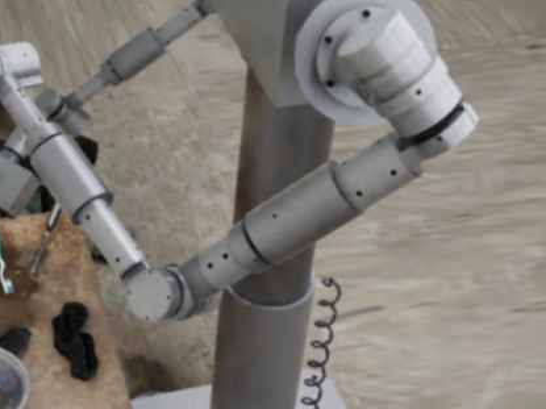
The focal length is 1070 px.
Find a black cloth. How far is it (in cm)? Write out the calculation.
Pixel: (79, 355)
Edges: (54, 347), (93, 338)
Size in pixels = √((93 - 54)² + (347 - 338)²) = 40 px
Actual size ≈ 6.7 cm
Distance from the camera = focal length · actual size / size in pixels = 1070 · 6.7 / 40 = 179.2 cm
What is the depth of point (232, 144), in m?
3.492
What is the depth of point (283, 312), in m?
1.739
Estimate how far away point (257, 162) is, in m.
1.583
